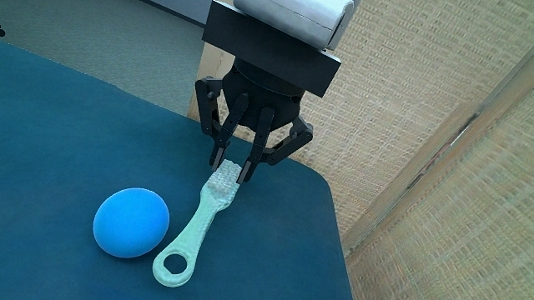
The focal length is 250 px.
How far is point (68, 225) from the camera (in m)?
0.241
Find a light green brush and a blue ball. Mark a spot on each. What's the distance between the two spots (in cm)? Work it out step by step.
Light green brush: at (193, 237), depth ≈ 22.1 cm
Blue ball: at (137, 213), depth ≈ 21.2 cm
Difference across the image ≈ 5.0 cm
Depth difference = 22.1 − 21.2 = 0.9 cm
Straight-line distance = √(difference across the image² + depth difference²) = √(5.0² + 0.9²) = 5.1 cm
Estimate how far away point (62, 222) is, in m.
0.241
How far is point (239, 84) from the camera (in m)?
0.245
